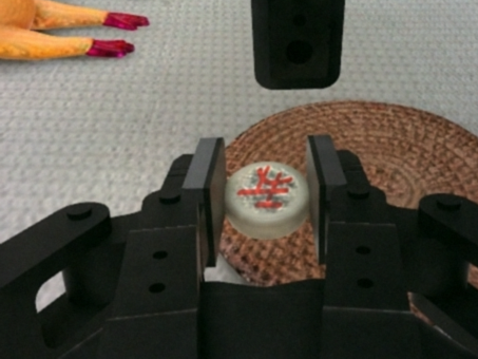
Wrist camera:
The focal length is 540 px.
The horizontal offset in the image from the tool tip to the rubber chicken at 21,19 is 0.176 m left.
The fingertips would come level with the rubber chicken at 21,19 after a forward move of 0.249 m.
